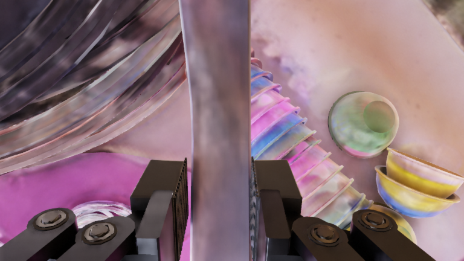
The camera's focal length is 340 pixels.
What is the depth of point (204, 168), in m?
0.083
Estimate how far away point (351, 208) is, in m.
0.222
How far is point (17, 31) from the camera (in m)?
0.177
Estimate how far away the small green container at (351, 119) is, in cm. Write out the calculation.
True size ≈ 5.6 cm
Edges: (328, 113), (395, 135)
Size in the image = sqrt((395 - 328)^2 + (135 - 113)^2) = 71 px
Depth = focal length * true size / size in the image = 340 * 5.6 / 71 = 26.8 cm
